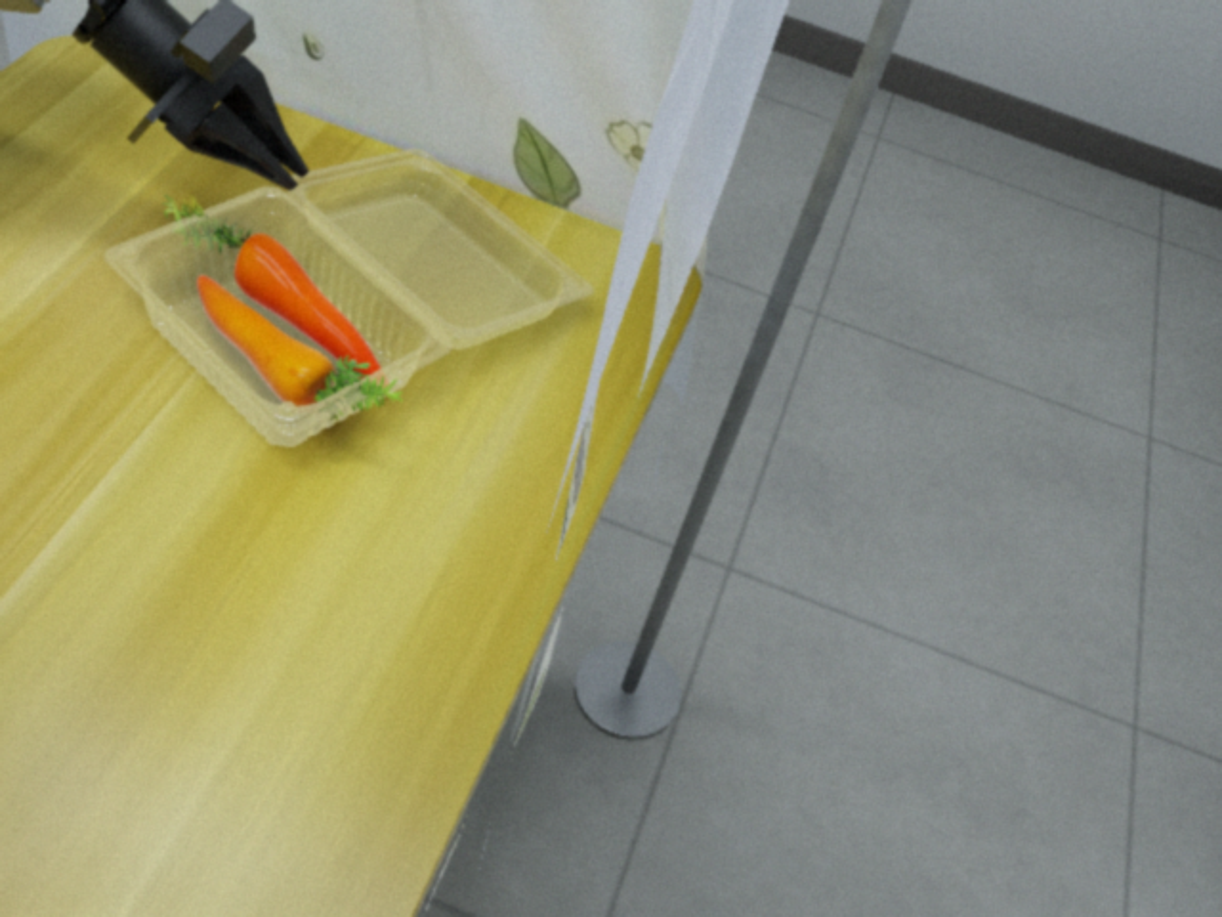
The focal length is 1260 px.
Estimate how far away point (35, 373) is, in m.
0.844
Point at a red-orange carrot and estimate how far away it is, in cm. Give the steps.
Location: (258, 258)
Opposite edges: (280, 317), (314, 283)
Apparent span = √((314 - 280)² + (317 - 283)²) = 48 px
True span ≈ 3.4 cm
Distance = focal length · true span / apparent span = 1260 · 3.4 / 48 = 89.2 cm
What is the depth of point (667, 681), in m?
1.639
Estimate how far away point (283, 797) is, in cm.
68.8
